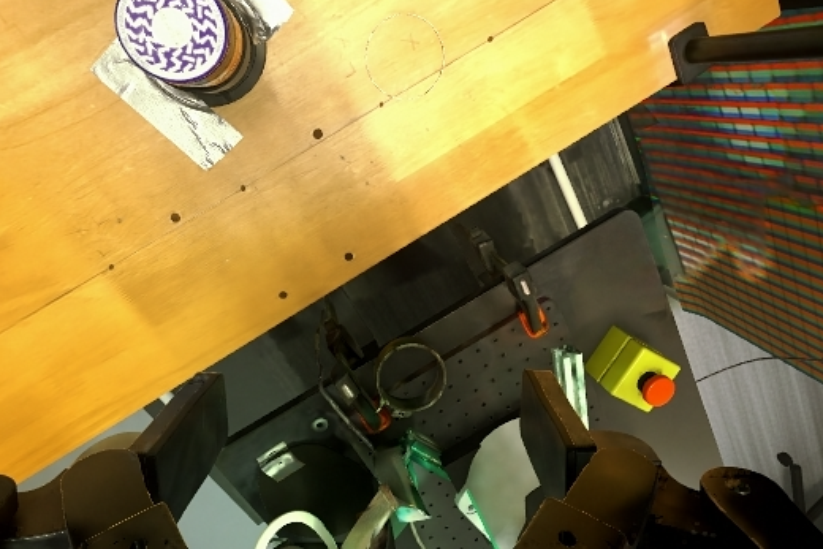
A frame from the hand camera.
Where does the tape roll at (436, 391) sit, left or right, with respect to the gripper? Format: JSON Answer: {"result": "right"}
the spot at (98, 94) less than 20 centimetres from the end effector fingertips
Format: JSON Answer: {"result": false}
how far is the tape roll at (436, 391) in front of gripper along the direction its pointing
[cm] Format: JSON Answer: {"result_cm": 38.5}
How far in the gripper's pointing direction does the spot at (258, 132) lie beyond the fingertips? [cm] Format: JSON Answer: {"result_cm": 33.1}
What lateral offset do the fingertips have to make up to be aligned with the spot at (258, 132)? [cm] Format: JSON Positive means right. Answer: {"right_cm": -12.4}
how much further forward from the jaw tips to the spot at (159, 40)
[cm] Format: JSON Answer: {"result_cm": 18.2}
